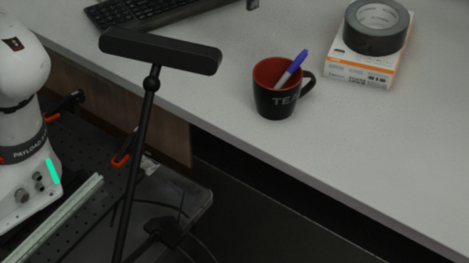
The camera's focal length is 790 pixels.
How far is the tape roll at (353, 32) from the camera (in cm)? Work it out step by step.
Real size ≈ 11.4 cm
Edges: (343, 21), (406, 32)
Apparent size = √((406 − 343)² + (32 − 21)²) = 64 px
Depth = focal length × real size ÷ apparent size = 790 × 11.4 ÷ 64 = 140.7 cm
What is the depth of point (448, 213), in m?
1.27
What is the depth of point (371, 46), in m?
1.45
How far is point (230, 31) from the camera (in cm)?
161.3
